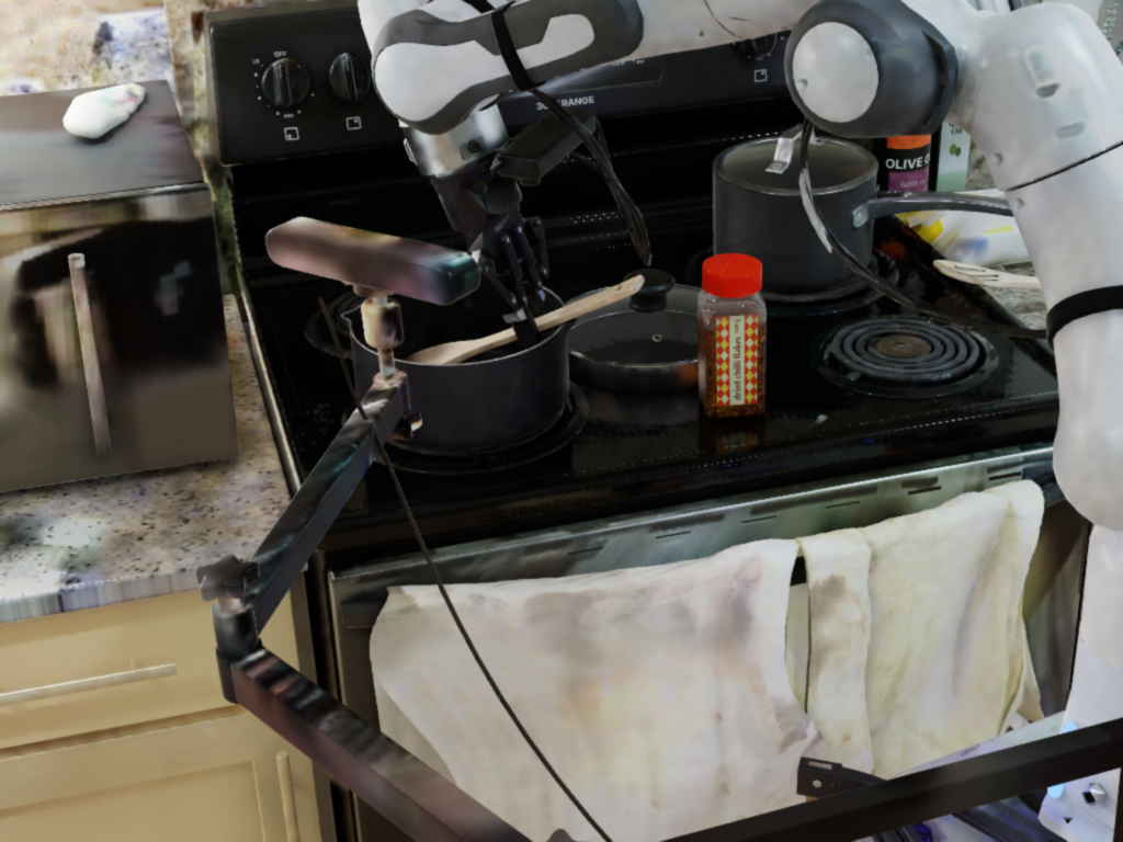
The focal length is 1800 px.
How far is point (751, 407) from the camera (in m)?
1.707
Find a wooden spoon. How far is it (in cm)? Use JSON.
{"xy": [600, 298], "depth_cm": 163.1}
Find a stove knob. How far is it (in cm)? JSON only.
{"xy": [348, 70], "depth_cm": 193.2}
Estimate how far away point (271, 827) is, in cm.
179.0
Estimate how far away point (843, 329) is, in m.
1.845
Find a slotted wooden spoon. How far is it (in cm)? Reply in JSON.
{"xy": [970, 275], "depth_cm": 195.2}
